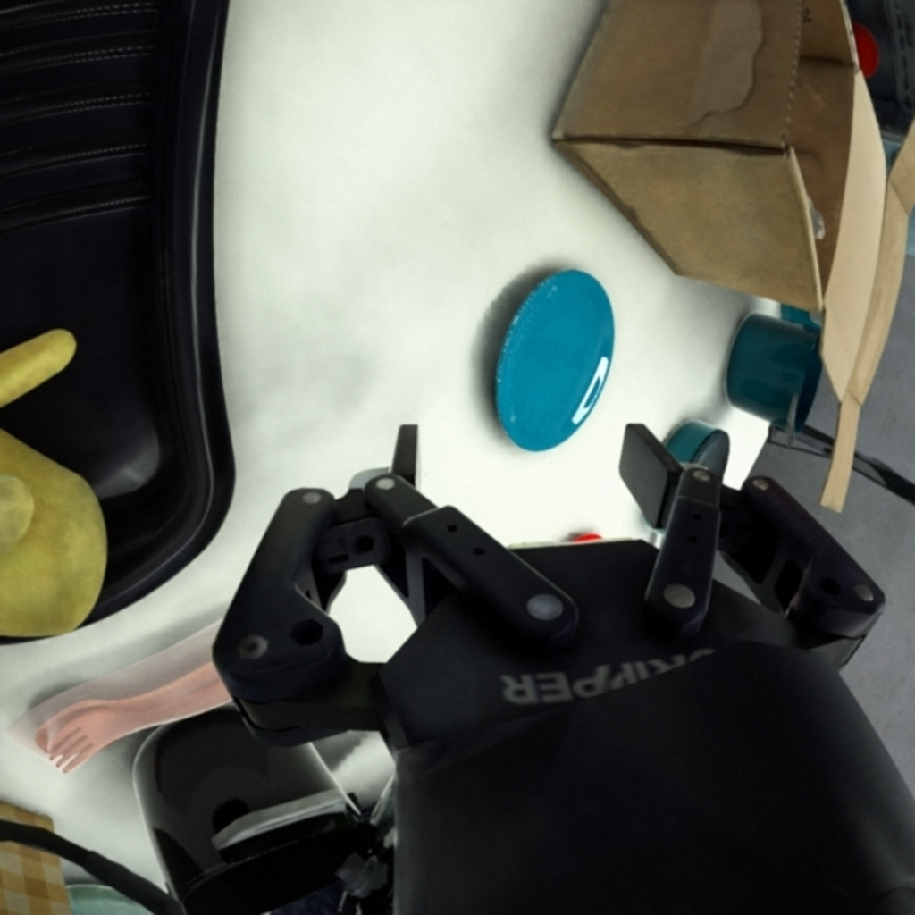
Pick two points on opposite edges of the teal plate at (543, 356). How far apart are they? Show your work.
Actual size ≈ 9.7 cm
Edge pixels: (525, 450), (584, 271)
Size in the image = √((584 − 525)² + (450 − 271)²) = 188 px
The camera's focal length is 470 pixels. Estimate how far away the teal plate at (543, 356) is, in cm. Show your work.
Depth = focal length × actual size / size in the image = 470 × 9.7 / 188 = 24.2 cm
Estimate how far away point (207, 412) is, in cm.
12.2
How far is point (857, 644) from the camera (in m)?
0.075
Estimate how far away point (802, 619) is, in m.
0.079
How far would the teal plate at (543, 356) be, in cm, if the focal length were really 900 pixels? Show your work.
Depth = focal length × actual size / size in the image = 900 × 9.7 / 188 = 46.4 cm
